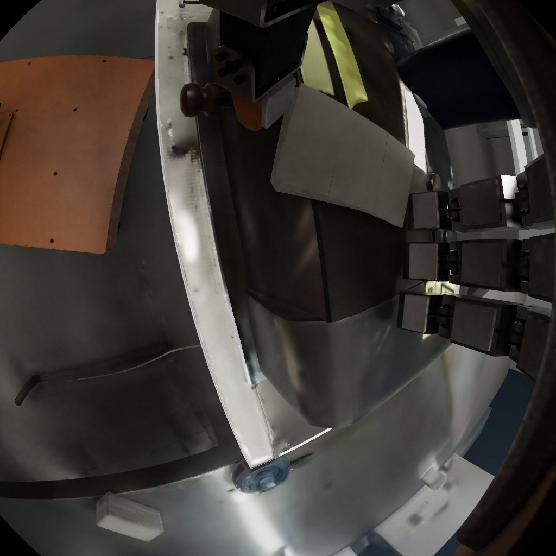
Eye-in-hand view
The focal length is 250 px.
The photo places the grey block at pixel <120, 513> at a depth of 0.23 m.
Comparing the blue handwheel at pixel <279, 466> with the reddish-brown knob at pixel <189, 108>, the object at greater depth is the blue handwheel.
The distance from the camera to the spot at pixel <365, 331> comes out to 0.18 m.
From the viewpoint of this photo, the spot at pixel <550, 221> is 0.06 m away.
